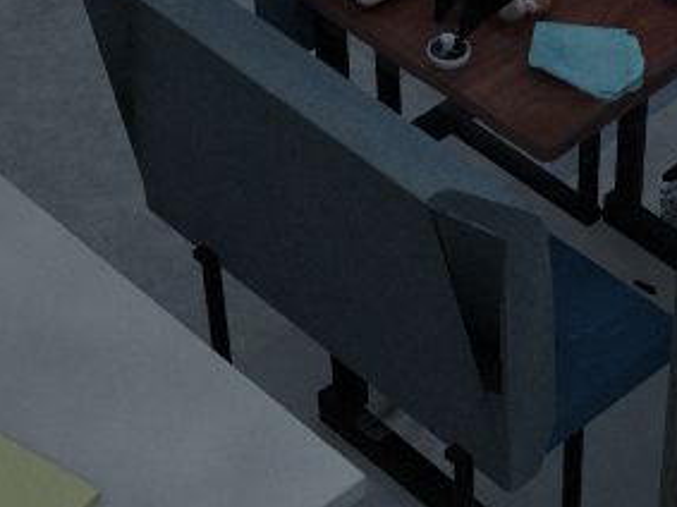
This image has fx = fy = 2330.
Ranking the spot at (656, 247) and the spot at (216, 211) by distance from the camera, which comes out farther? Tell me briefly.

the spot at (656, 247)

Quick one: depth of the light turquoise cloth at (577, 49)? Tell me briefly.

2.45 meters, roughly.

Compute the depth of the spot at (596, 175) in camera coordinates. Answer in a sentence.

I'd say 3.27 meters.

Compared with the spot at (305, 479), is the spot at (580, 446) closer to the camera?

No

Is the spot at (489, 350) nearer than 4 meters to the camera or not?

Yes

dist the light turquoise cloth at (577, 49) to the spot at (489, 350)? Answer in a sentence.

It comes to 0.37 meters.

